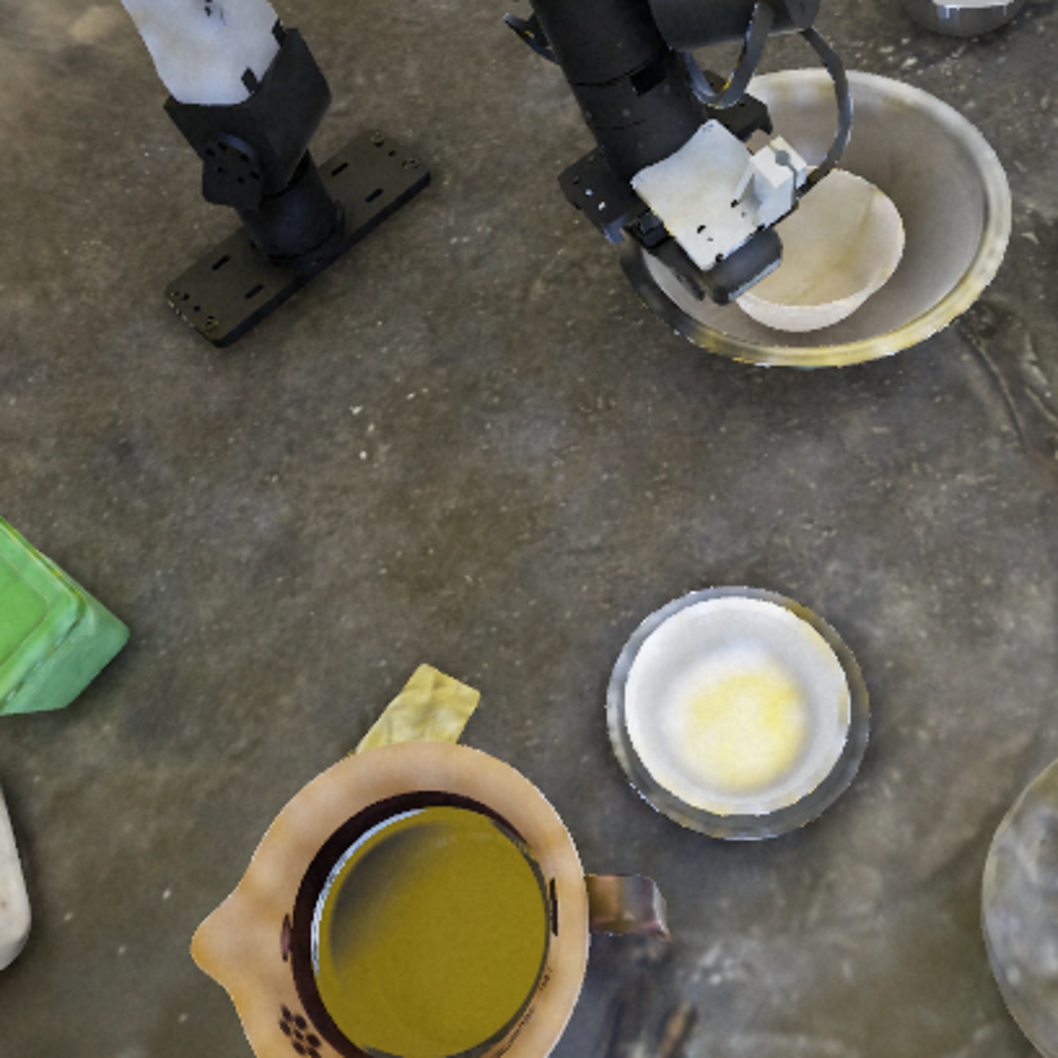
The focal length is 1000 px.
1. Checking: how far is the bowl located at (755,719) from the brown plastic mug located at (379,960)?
~21.9 centimetres
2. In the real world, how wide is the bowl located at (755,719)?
10.9 centimetres or so.
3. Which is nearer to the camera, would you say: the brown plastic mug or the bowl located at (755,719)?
The brown plastic mug is the nearer one.
